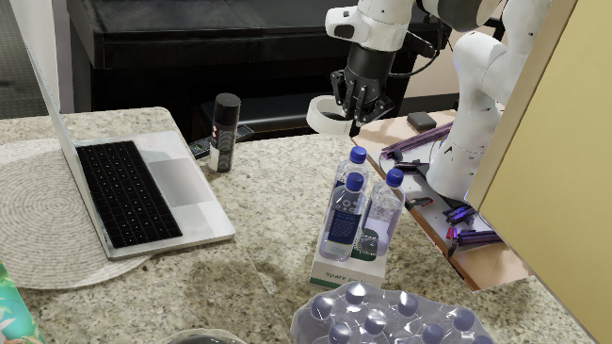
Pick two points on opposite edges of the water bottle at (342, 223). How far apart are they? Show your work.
True size ≈ 6.2 cm
Edge pixels: (325, 218), (359, 228)
Apparent size = √((359 − 325)² + (228 − 218)²) = 35 px
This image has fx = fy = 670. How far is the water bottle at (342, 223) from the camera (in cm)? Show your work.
Depth = focal length × true size / apparent size = 670 × 6.2 / 35 = 118.7 cm
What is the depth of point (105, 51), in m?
2.06
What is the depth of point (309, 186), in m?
1.51
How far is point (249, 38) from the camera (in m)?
2.27
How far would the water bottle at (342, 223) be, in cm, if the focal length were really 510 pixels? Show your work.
Depth = focal length × true size / apparent size = 510 × 6.2 / 35 = 90.3 cm
